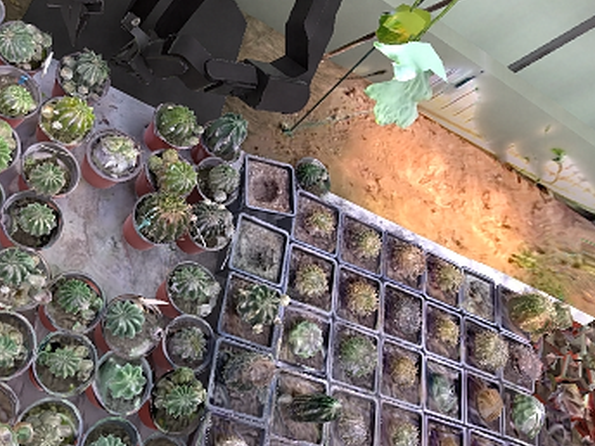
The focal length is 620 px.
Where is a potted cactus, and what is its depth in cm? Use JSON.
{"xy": [179, 395], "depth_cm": 113.9}
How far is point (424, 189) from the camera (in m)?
2.721
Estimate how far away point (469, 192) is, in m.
2.845
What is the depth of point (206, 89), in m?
1.332
